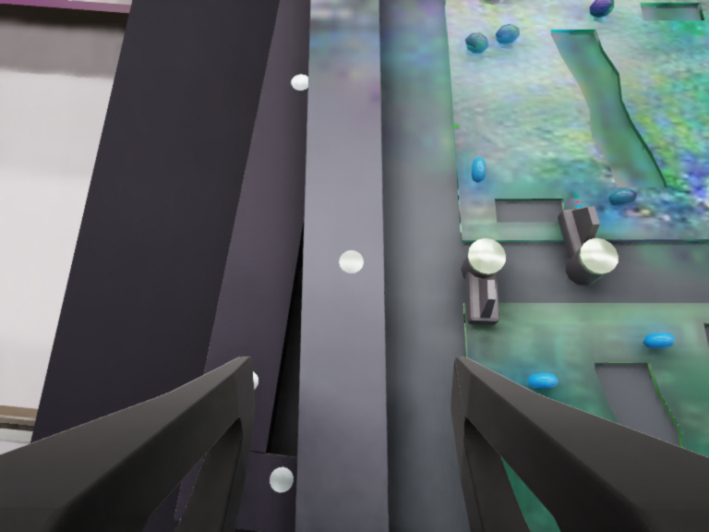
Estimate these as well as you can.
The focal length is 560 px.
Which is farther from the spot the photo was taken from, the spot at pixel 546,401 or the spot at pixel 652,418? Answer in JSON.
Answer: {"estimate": "spot at pixel 652,418"}
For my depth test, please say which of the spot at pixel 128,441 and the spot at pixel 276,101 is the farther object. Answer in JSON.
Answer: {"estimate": "spot at pixel 276,101"}
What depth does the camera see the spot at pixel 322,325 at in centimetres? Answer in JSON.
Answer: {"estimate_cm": 14}
